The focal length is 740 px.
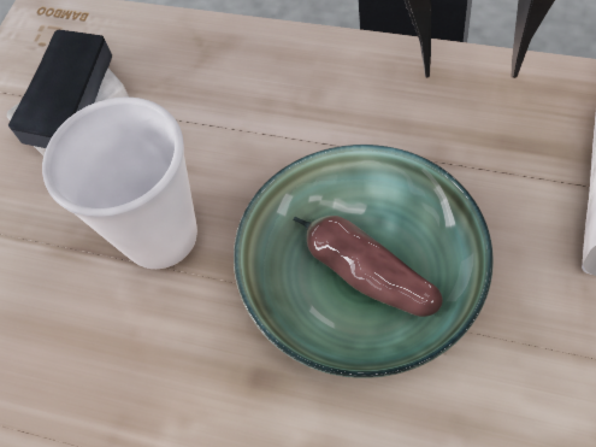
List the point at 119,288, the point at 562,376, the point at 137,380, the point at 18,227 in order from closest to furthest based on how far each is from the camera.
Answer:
the point at 562,376, the point at 137,380, the point at 119,288, the point at 18,227

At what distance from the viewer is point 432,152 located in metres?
0.67

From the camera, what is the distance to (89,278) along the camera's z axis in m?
0.65

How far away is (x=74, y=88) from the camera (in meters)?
0.69

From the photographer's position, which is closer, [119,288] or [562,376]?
[562,376]

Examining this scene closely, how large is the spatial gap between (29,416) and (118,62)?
0.36 metres

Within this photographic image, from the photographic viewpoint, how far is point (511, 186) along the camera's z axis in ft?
2.10

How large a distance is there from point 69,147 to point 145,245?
94 mm

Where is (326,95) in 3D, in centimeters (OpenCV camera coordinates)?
(2.8, -12.3, 71.2)

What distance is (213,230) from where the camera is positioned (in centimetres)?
65.4

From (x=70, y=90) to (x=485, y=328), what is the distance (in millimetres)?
428

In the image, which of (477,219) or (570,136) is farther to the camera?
(570,136)

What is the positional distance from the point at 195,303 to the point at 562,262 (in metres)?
0.31

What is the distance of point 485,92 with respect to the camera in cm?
69.3

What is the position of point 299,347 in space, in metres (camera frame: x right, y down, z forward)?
(0.001, 0.093, 0.552)

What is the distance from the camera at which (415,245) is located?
0.61m

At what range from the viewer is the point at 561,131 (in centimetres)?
66.1
